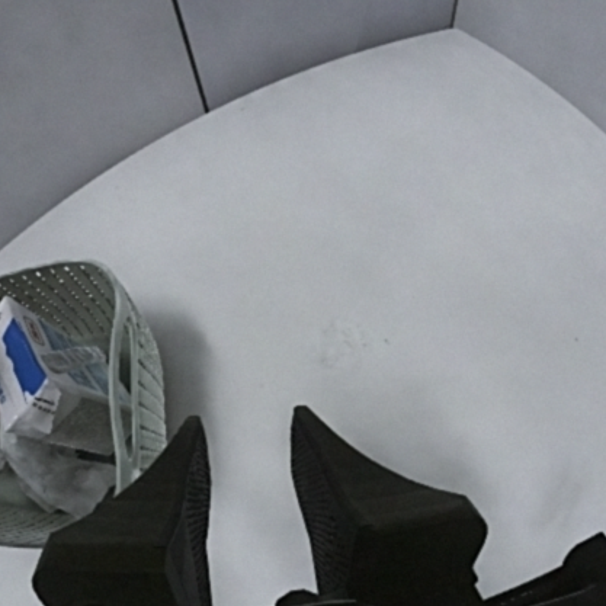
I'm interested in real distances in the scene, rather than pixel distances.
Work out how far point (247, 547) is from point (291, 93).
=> 40.9 centimetres
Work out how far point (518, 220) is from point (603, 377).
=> 14.6 centimetres
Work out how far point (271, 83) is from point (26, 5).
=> 26.6 centimetres
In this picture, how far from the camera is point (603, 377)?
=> 23.5 centimetres
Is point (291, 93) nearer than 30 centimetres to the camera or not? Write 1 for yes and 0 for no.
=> 0
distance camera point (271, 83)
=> 38.6 centimetres
